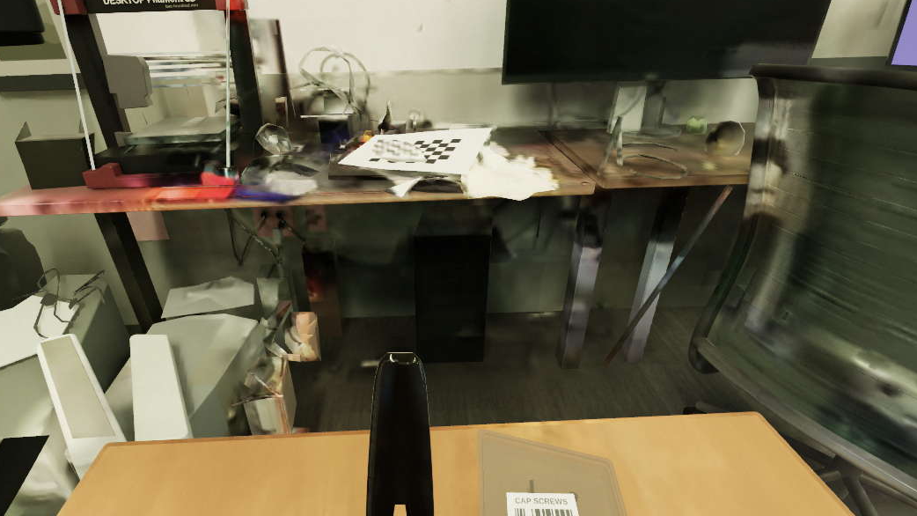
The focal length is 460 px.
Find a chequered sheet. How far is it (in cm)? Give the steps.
Location: (455, 160)
Opposite edges: (342, 159), (488, 154)
Size in pixels = √((488 − 342)² + (159 − 154)²) = 146 px
Real size ≈ 35.4 cm
Distance from the camera = focal length × real size / size in pixels = 460 × 35.4 / 146 = 111.5 cm
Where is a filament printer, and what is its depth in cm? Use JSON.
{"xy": [145, 153], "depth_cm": 102.2}
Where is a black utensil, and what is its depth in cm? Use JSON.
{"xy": [388, 443], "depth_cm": 9.8}
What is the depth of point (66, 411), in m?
0.83
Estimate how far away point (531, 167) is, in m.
1.08
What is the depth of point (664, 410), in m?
1.39
